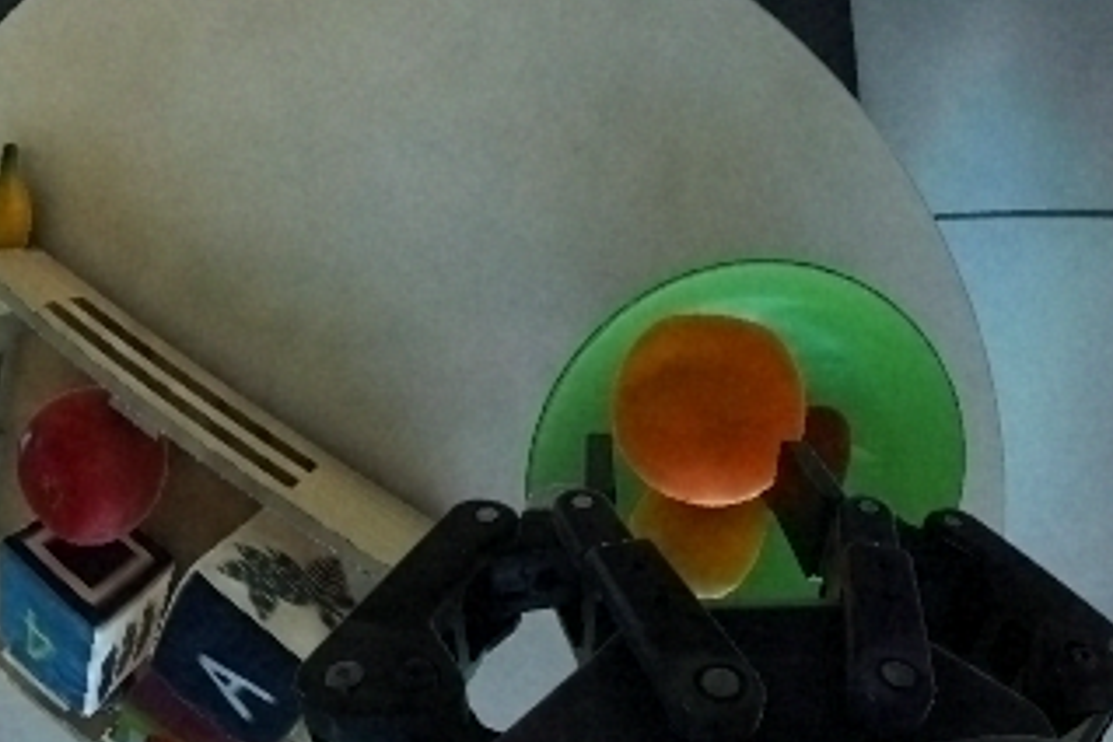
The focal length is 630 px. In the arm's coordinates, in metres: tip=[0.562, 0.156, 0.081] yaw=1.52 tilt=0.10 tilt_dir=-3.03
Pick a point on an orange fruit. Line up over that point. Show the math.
Orange fruit: at (670, 407)
Where the gripper would land: (683, 441)
Gap right in the image ≈ -0.005 m
Gap up in the image ≈ 0.010 m
Image right, in the arm's axes = (cos(yaw), sin(yaw)) = (cos(1.52), sin(1.52)) = (0.051, 0.999)
Image up, in the arm's axes = (-sin(yaw), cos(yaw)) = (-0.999, 0.051)
Move = gap right * image right + gap up * image up = -0.005 * (0.051, 0.999) + 0.010 * (-0.999, 0.051) = (-0.010, -0.004) m
New position = tip + move = (0.562, 0.156) + (-0.010, -0.004) = (0.552, 0.152) m
Length of the move = sqrt((-0.010)^2 + (-0.004)^2) = 0.011 m
Lined up already (within 0.02 m)? 0.011 < 0.02, so yes
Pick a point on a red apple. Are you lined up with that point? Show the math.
Red apple: at (82, 463)
Where the gripper would land: (683, 441)
Gap right in the image ≈ -0.249 m
Gap up in the image ≈ -0.018 m
Image right, in the arm's axes = (cos(yaw), sin(yaw)) = (cos(1.52), sin(1.52)) = (0.051, 0.999)
Image up, in the arm's axes = (-sin(yaw), cos(yaw)) = (-0.999, 0.051)
Move = gap right * image right + gap up * image up = -0.249 * (0.051, 0.999) + (-0.018) * (-0.999, 0.051) = (0.005, -0.250) m
New position = tip + move = (0.562, 0.156) + (0.005, -0.250) = (0.567, -0.094) m
Length of the move = sqrt(0.005^2 + (-0.250)^2) = 0.250 m
Lined up (within 0.02 m)? 0.250 >= 0.02, so no
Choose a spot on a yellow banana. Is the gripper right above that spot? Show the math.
Yellow banana: at (5, 197)
Where the gripper would land: (683, 441)
Gap right in the image ≈ -0.348 m
Gap up in the image ≈ 0.115 m
Image right, in the arm's axes = (cos(yaw), sin(yaw)) = (cos(1.52), sin(1.52)) = (0.051, 0.999)
Image up, in the arm's axes = (-sin(yaw), cos(yaw)) = (-0.999, 0.051)
Move = gap right * image right + gap up * image up = -0.348 * (0.051, 0.999) + 0.115 * (-0.999, 0.051) = (-0.133, -0.342) m
New position = tip + move = (0.562, 0.156) + (-0.133, -0.342) = (0.429, -0.186) m
Length of the move = sqrt((-0.133)^2 + (-0.342)^2) = 0.367 m
Lined up (within 0.02 m)? 0.367 >= 0.02, so no
